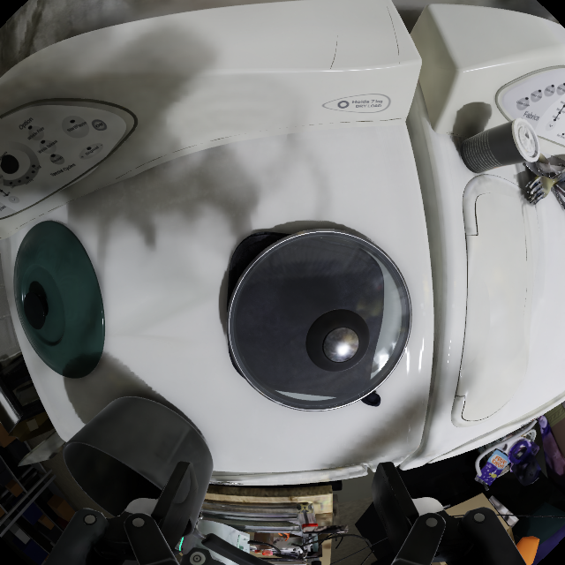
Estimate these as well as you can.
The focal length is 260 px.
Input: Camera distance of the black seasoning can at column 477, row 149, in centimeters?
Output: The z-distance from the camera to the black seasoning can at column 477, row 149 is 18.8 centimeters.
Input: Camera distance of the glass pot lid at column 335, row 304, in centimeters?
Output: The z-distance from the camera to the glass pot lid at column 335, row 304 is 22.3 centimeters.
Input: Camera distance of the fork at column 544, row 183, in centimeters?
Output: The z-distance from the camera to the fork at column 544, row 183 is 19.4 centimeters.
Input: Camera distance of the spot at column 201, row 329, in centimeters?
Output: The z-distance from the camera to the spot at column 201, row 329 is 27.6 centimeters.
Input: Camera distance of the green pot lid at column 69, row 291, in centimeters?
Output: The z-distance from the camera to the green pot lid at column 69, row 291 is 25.9 centimeters.
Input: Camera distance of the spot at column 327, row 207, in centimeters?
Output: The z-distance from the camera to the spot at column 327, row 207 is 24.9 centimeters.
